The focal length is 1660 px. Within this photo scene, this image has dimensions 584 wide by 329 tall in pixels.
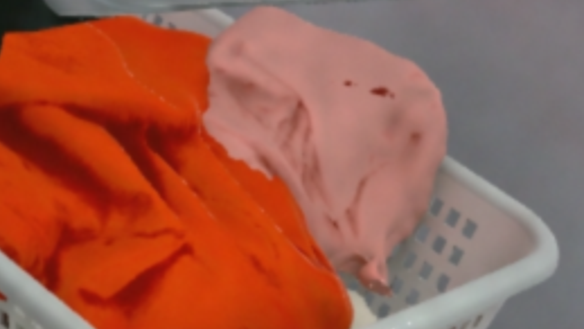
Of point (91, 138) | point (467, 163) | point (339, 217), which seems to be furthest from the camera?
point (467, 163)

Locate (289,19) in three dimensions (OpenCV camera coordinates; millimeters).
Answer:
(-1, -70, 808)

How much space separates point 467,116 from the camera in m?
0.845

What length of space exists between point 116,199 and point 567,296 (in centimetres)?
25.5

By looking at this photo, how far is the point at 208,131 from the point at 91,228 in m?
0.103

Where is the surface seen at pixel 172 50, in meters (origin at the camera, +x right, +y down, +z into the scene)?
(-0.057, -0.054, 0.788)

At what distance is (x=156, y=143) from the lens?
711 millimetres

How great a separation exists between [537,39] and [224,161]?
17.5 cm

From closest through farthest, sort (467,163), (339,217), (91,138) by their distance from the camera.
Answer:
(91,138) < (339,217) < (467,163)

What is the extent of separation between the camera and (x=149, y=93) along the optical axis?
0.708 metres

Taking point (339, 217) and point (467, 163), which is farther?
point (467, 163)

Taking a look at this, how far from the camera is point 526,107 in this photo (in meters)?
0.816

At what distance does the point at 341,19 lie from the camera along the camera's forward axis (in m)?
0.905

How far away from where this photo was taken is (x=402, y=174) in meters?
0.775

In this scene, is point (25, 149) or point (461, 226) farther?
point (461, 226)

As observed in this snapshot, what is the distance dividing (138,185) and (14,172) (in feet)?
0.164

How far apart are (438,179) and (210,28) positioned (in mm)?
158

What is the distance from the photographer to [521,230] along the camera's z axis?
0.755 metres

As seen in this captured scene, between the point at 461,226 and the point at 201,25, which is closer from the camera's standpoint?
the point at 461,226

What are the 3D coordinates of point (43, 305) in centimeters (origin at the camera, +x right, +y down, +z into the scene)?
(-8.8, 5.0, 58.8)

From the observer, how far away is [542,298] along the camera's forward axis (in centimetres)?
82.2

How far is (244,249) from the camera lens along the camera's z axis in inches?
26.52
